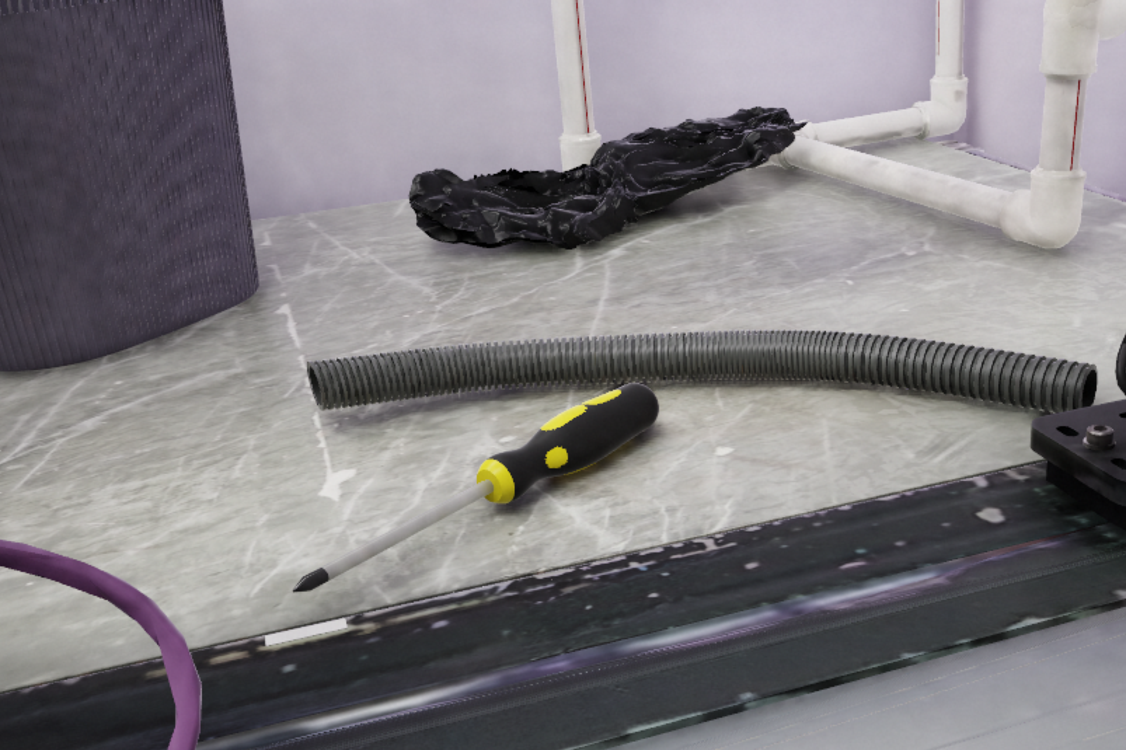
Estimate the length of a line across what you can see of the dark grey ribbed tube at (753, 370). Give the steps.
True size ≈ 37.7 cm
Endpoints: (307, 369), (1097, 372)
Size in the image = √((1097 − 307)² + (372 − 369)²) = 790 px
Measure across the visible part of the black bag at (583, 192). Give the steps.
True size ≈ 28.2 cm
Endpoints: (417, 226), (769, 156)
Size in the image = √((769 − 417)² + (226 − 156)²) = 359 px
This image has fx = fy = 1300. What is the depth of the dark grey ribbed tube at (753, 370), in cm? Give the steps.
Depth = focal length × true size ÷ size in the image = 1300 × 37.7 ÷ 790 = 62.0 cm
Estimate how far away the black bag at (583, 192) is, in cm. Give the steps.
Depth = focal length × true size ÷ size in the image = 1300 × 28.2 ÷ 359 = 102.1 cm
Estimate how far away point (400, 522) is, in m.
0.55
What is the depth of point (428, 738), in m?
0.40
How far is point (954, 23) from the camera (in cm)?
118.2
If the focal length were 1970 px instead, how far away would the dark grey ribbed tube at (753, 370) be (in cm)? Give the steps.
Depth = focal length × true size ÷ size in the image = 1970 × 37.7 ÷ 790 = 94.0 cm
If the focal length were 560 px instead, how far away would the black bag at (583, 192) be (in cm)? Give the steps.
Depth = focal length × true size ÷ size in the image = 560 × 28.2 ÷ 359 = 44.0 cm
